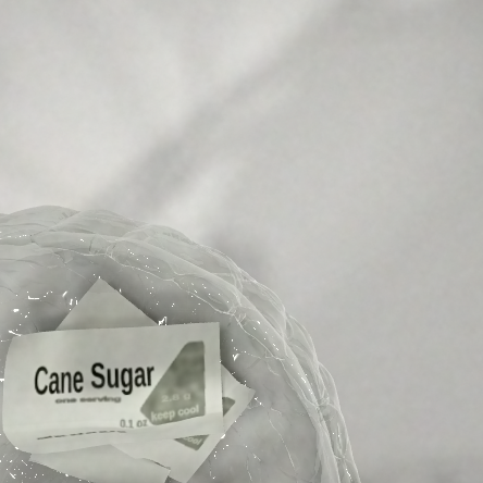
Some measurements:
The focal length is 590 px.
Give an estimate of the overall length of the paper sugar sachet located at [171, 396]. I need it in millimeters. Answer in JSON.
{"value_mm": 55}
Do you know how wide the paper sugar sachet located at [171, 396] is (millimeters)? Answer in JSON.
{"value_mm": 32}
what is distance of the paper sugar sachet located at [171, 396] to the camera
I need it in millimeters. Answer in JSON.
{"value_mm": 157}
